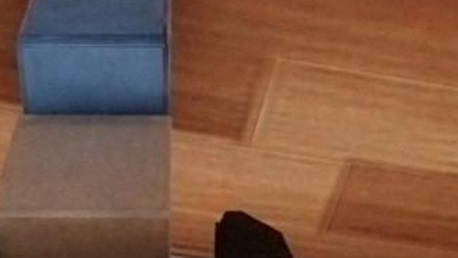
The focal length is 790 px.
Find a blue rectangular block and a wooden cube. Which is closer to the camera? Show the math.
Blue rectangular block: at (88, 25), depth: about 15.0 cm
Wooden cube: at (112, 236), depth: about 13.0 cm
Depths: 13.0 < 15.0
Closer: wooden cube
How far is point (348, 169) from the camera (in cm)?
23.5
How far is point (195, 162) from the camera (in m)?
0.234
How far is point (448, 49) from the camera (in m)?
0.215
